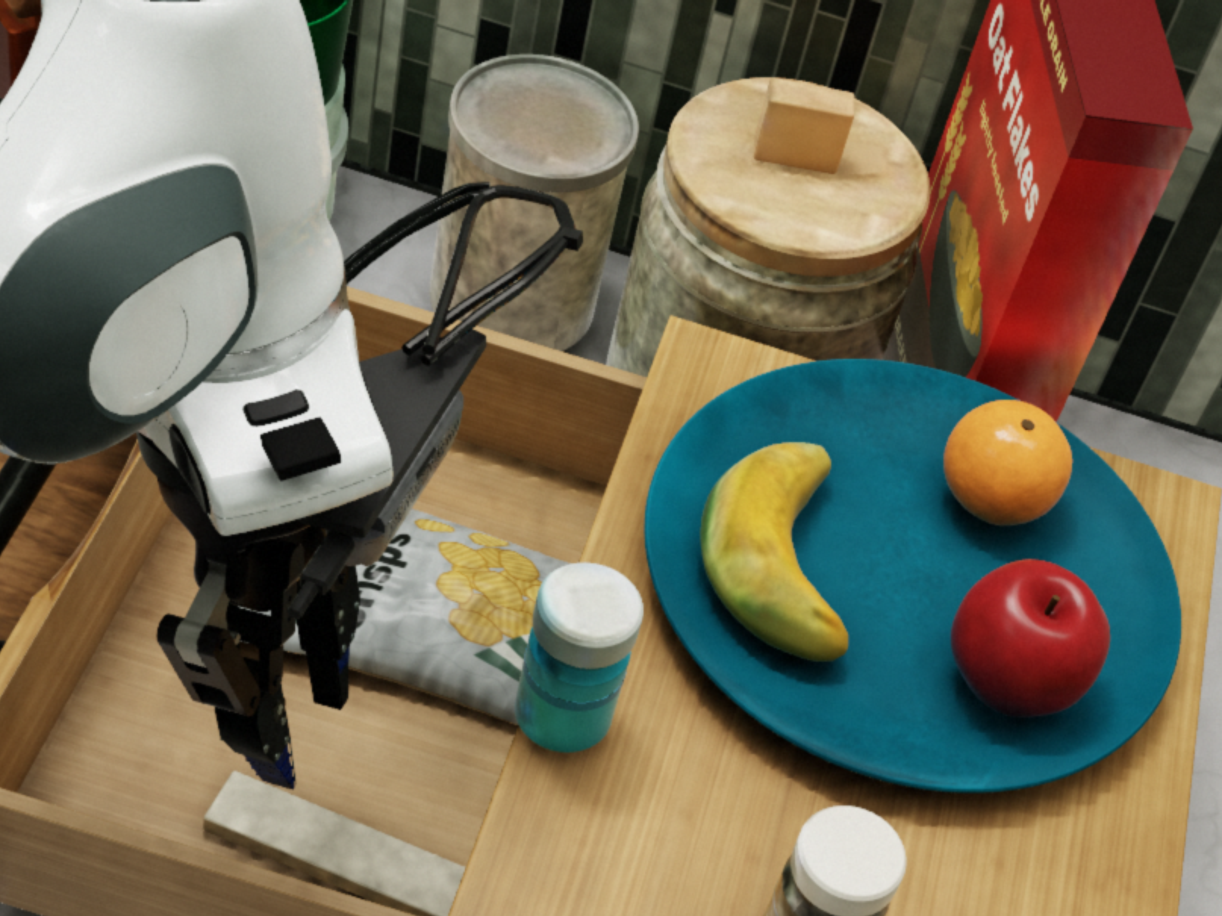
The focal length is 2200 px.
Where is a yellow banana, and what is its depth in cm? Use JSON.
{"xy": [795, 626], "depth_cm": 98.4}
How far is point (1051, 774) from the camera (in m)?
0.97
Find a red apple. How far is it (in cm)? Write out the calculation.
Location: (1036, 630)
Opposite edges: (987, 574), (1073, 703)
Apparent size = sqrt((1073 - 987)^2 + (703 - 574)^2) = 155 px
Physical size: about 6.9 cm
Distance from the camera = focal length * physical size / apparent size = 2200 * 6.9 / 155 = 97.9 cm
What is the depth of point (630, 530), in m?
1.04
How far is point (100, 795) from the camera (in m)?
1.01
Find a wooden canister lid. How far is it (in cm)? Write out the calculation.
Location: (786, 183)
Opposite edges: (666, 144), (926, 209)
Apparent size = sqrt((926 - 666)^2 + (209 - 144)^2) = 268 px
Physical size: about 14.3 cm
Distance from the camera = focal length * physical size / apparent size = 2200 * 14.3 / 268 = 117.4 cm
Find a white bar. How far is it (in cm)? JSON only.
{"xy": [341, 863], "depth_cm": 100.3}
